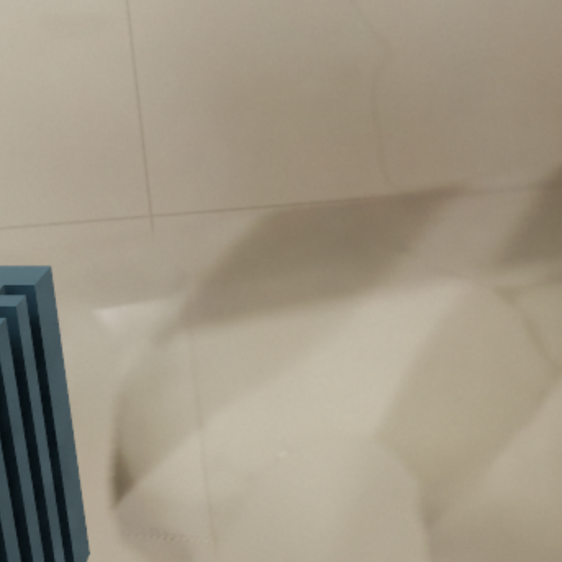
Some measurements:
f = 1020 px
- Can you tell how far pixel (13, 536) is from the camera?
- ~2.5 inches
- Report the depth value at pixel (53, 482).
- ~3.0 inches
- Tell me how far into the scene pixel (59, 367) sits, measured from the camera.
- ~3.0 inches
- distance camera pixel (23, 543)
- ~2.7 inches
